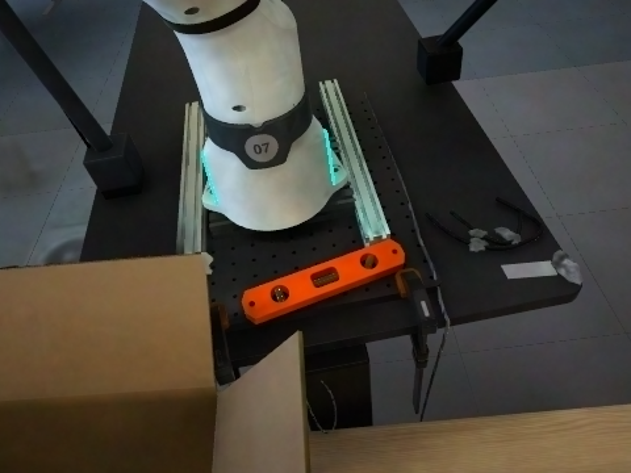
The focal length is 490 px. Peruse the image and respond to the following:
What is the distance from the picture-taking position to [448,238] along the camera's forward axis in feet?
2.022

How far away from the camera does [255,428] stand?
0.981 feet

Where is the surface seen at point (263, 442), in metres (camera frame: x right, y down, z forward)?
(-0.030, 0.120, 0.287)

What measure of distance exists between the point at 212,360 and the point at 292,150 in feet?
0.828

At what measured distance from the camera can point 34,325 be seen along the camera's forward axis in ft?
1.222

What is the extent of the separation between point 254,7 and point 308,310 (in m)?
0.313

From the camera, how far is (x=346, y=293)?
0.564 meters

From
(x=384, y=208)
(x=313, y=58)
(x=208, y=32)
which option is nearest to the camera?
(x=208, y=32)

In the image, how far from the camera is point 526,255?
1.919 feet

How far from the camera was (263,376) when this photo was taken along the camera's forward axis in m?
0.316

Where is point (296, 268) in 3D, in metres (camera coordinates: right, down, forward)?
(-0.023, 0.039, 0.599)

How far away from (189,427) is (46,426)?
113 mm

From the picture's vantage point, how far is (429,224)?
0.637 meters

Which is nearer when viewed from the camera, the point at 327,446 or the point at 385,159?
the point at 327,446

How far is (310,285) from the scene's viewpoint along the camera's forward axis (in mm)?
545

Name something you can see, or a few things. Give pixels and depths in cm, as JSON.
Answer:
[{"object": "spirit level", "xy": [384, 255], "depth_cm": 56.5}]

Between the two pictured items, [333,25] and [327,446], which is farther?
[333,25]

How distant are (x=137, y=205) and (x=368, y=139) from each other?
0.359 metres
